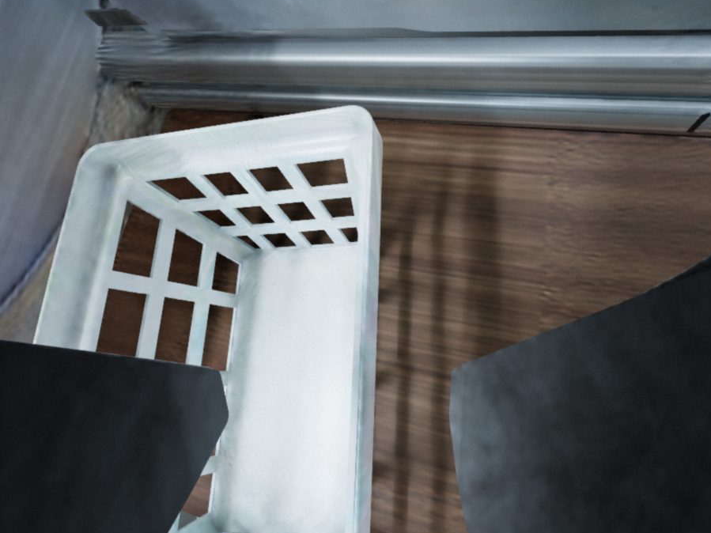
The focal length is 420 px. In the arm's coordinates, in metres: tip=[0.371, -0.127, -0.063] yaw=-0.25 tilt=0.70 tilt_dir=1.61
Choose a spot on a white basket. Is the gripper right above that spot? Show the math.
White basket: at (282, 353)
Spot straight below the gripper: (361, 387)
Error right in the image ~ -0.056 m
Error up in the image ~ 0.008 m
Image right, in the arm's axes = (cos(yaw), sin(yaw)) = (cos(-0.25), sin(-0.25)) = (0.969, -0.247)
Image up, in the arm's axes = (-sin(yaw), cos(yaw)) = (0.247, 0.969)
Move = error right * image right + error up * image up = -0.056 * (0.969, -0.247) + 0.008 * (0.247, 0.969) = (-0.052, 0.022) m
Goal = tip + move = (0.371, -0.127) + (-0.052, 0.022) = (0.319, -0.105) m
Distance to move = sqrt((-0.052)**2 + 0.022**2) = 0.056 m
Lined up (within 0.02 m)? 0.056 >= 0.02, so no
